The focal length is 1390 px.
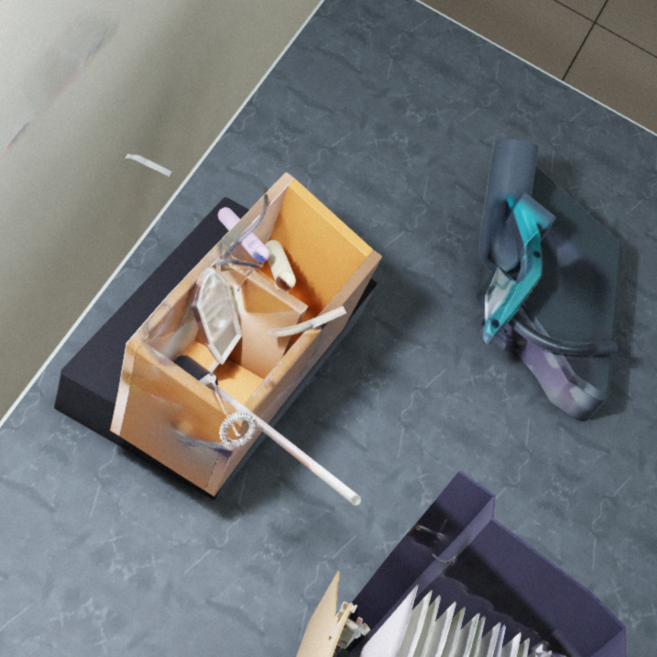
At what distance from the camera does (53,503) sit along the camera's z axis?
1.03 meters

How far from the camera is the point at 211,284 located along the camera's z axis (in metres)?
0.96

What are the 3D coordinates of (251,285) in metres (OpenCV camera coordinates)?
(-0.054, -0.030, 0.973)

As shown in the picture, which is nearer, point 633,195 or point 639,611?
point 639,611

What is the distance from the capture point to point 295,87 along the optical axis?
1.30 metres

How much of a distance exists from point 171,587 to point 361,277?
0.27 m

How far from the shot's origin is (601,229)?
4.079 ft

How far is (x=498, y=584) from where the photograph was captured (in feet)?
2.63

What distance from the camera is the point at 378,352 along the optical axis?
46.07 inches

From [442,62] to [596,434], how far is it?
411 mm

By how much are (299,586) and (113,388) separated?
0.20m

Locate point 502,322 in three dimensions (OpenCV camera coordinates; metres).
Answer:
(0.140, -0.005, 1.118)

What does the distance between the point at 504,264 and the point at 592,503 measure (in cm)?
21.2

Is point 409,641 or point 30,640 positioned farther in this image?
point 30,640

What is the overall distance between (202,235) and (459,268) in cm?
25.3

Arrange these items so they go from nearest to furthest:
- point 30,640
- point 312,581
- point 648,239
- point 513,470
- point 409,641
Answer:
point 409,641, point 30,640, point 312,581, point 513,470, point 648,239

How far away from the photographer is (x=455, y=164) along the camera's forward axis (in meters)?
1.30

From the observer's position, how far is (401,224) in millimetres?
1247

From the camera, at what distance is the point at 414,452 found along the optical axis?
112.9 cm

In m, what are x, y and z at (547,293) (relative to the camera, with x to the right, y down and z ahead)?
(0.188, -0.030, 1.190)

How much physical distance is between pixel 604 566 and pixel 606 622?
37.1cm

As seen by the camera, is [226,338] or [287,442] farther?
[226,338]

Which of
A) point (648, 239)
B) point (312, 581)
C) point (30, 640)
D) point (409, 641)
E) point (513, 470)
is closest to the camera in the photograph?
point (409, 641)
